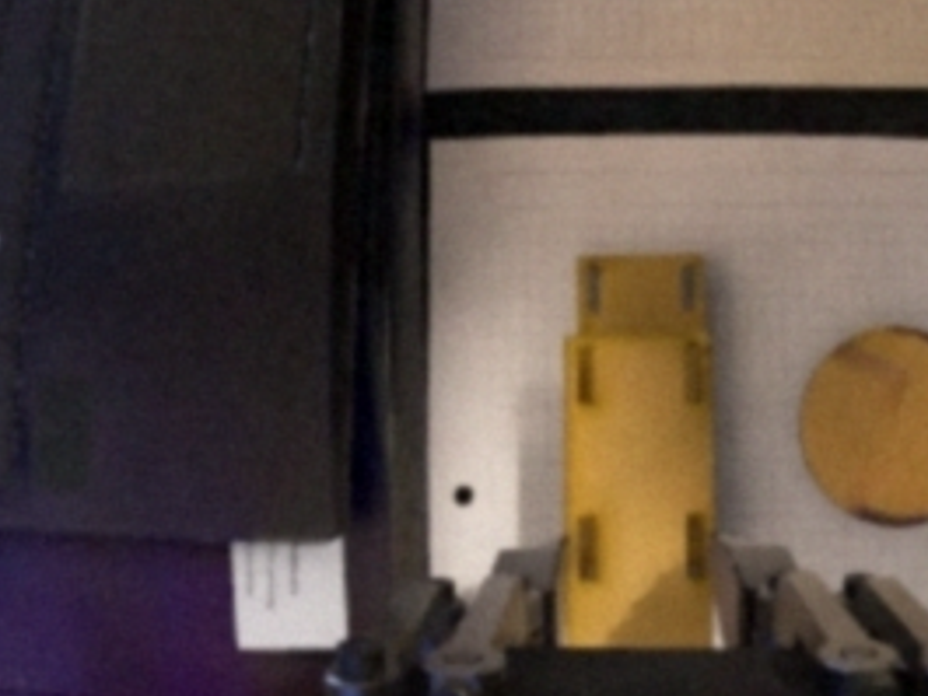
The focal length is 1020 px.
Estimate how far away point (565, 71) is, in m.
0.290
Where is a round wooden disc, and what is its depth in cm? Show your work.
Location: (870, 417)
Edges: (894, 325), (894, 527)
Size in the image = 527 - 325 = 202 px
Physical size ≈ 5.6 cm
Depth = focal length * physical size / size in the image = 1020 * 5.6 / 202 = 28.3 cm
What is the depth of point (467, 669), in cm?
12.6
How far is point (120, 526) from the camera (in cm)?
25.0
